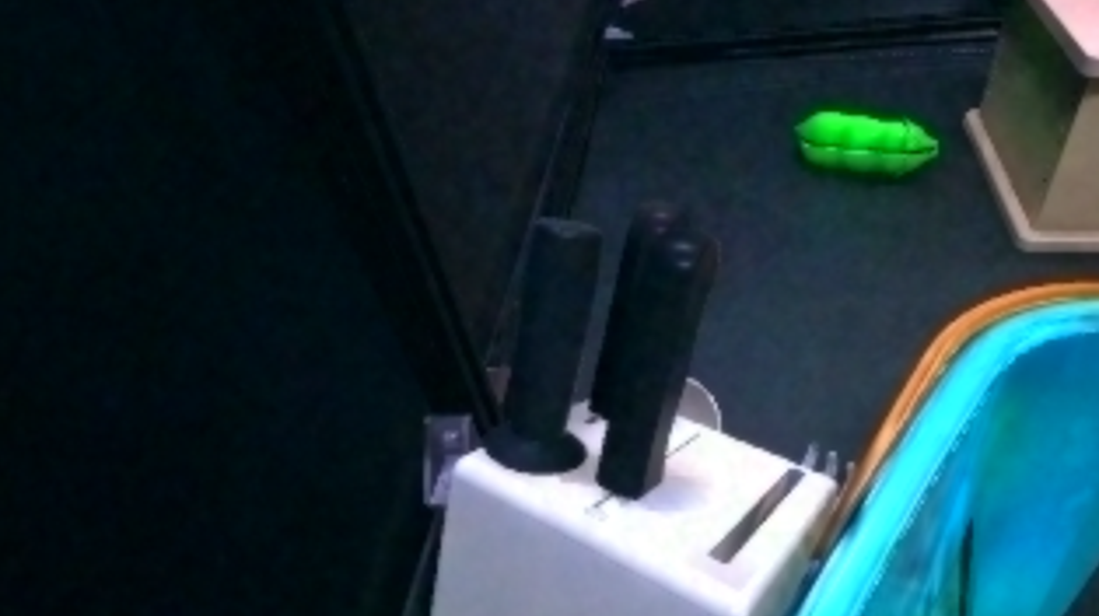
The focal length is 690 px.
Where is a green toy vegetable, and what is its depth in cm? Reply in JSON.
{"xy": [859, 131], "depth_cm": 43.1}
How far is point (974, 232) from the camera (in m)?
0.39
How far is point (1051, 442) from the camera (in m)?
0.18
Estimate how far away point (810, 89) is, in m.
0.54
